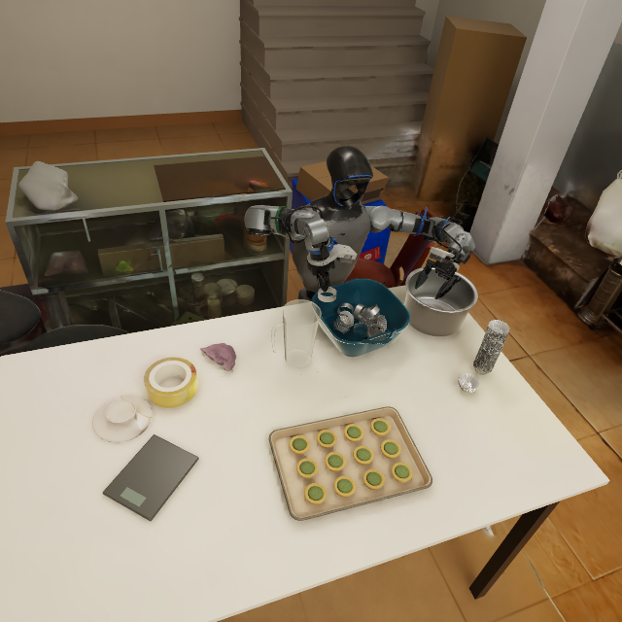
the clear plastic jug near <295, 310> depth - 1.36 meters
straight-line distance the yellow tape roll near <155, 378> to the black kitchen scale near <150, 475> - 0.26 meters
distance camera to the clear round lid near <134, 414> - 1.23 meters
depth at pixel <258, 151> - 2.39 meters
